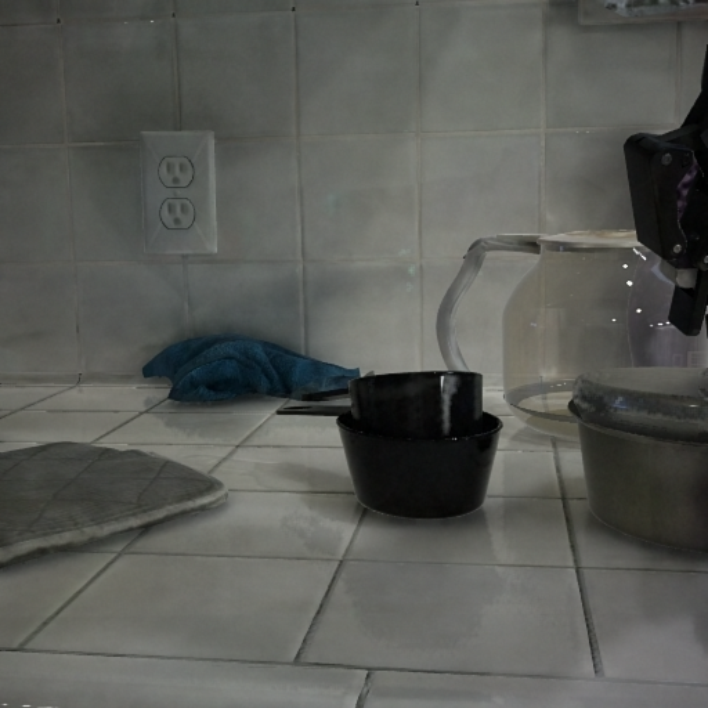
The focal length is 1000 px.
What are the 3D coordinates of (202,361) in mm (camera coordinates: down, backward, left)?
(7, -903, 136)

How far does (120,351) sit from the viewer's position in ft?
3.24

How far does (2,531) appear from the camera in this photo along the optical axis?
0.49 meters

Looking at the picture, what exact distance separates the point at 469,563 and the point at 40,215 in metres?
0.66

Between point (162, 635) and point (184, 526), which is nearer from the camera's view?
point (162, 635)

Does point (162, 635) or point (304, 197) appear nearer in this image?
point (162, 635)

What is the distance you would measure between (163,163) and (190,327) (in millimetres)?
157

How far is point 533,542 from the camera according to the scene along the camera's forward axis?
50.6cm

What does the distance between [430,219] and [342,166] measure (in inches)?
3.76

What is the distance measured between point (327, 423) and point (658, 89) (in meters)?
0.42

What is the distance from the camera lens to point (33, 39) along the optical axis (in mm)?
953

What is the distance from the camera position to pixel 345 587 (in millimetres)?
452

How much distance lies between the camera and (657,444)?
47.8 centimetres

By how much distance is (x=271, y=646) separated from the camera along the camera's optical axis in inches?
15.46

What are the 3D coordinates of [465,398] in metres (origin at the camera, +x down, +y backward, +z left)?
(0.025, -0.548, -0.061)

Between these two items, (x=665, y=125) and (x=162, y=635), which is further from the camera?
(x=665, y=125)

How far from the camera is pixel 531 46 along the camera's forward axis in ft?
2.91

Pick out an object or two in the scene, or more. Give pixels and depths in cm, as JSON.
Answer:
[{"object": "black measuring cup", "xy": [429, 463], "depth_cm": 52.6}, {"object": "blue cloth", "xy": [194, 378], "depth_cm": 87.5}, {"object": "gray pot holder", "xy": [42, 501], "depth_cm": 54.0}]
